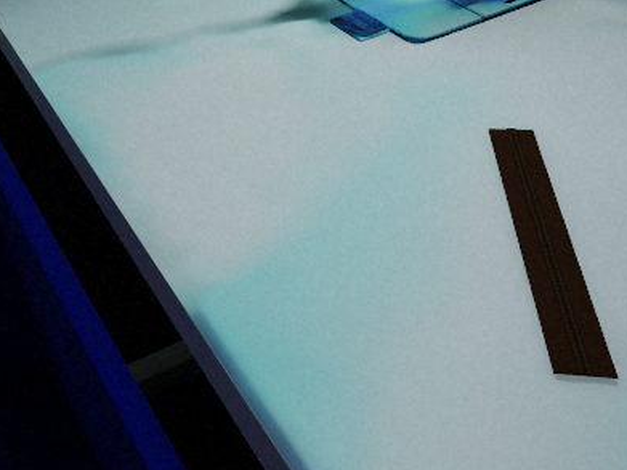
[request] Can you see whether point (212, 405) or point (127, 437) is farther from the camera?
[reply] point (212, 405)
[request] Can you see whether point (552, 271) or point (12, 76) is farther from the camera?
[reply] point (12, 76)
[request] Can you see whether point (172, 464) or point (92, 202) is farther from the camera?
[reply] point (92, 202)
[request] Tell me how far into the scene point (165, 457) sits, measured from the camera. [cm] Round it. Digits only.
[reply] 47
